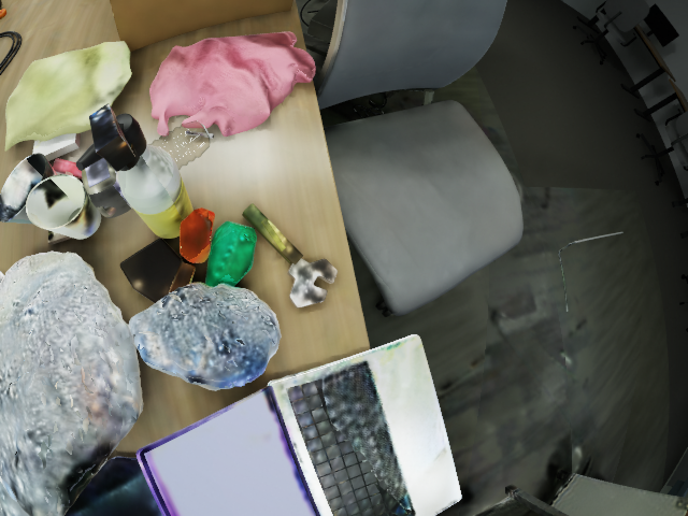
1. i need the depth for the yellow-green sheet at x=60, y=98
roughly 0.341 meters
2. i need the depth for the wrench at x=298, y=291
roughly 0.427 meters
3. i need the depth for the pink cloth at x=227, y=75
roughly 0.438 meters
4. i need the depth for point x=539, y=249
roughly 1.568 meters
